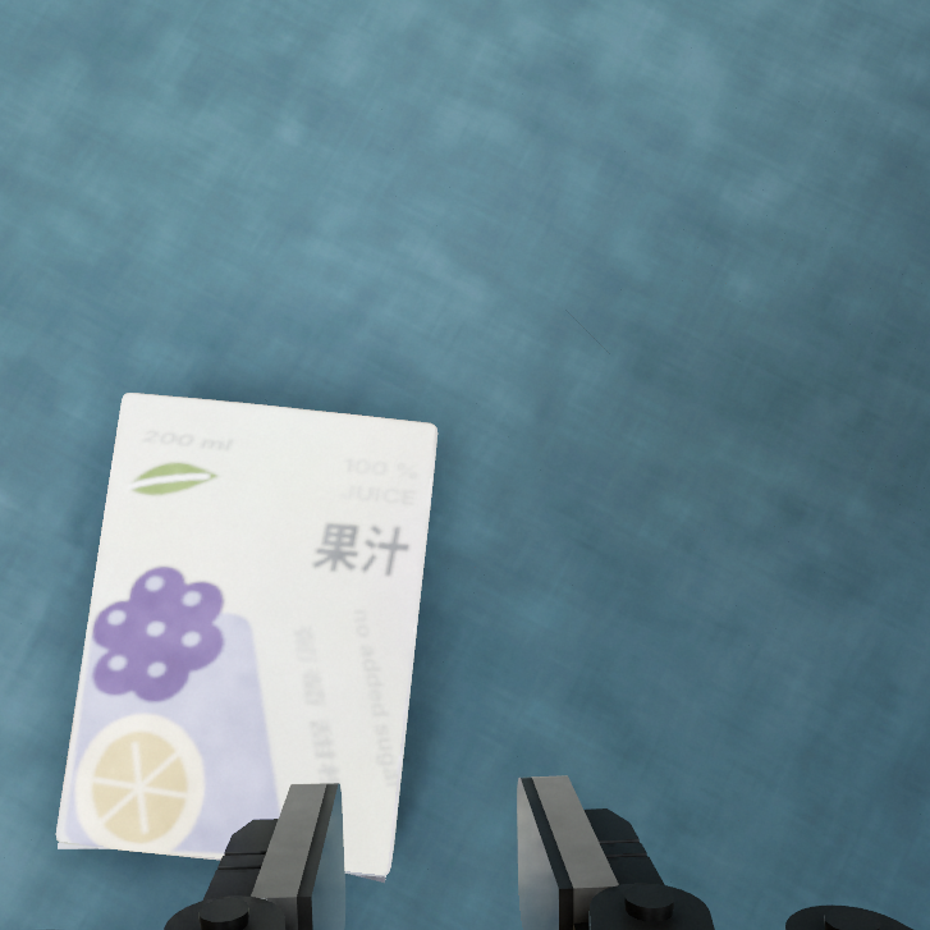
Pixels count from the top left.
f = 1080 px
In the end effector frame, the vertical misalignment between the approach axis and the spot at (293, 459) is 0.051 metres up.
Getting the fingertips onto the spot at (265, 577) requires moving 0.030 metres to the left, 0.029 metres up and 0.062 metres forward.
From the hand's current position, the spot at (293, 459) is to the left.
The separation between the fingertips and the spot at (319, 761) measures 0.056 metres.
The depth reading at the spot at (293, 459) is 0.208 metres.
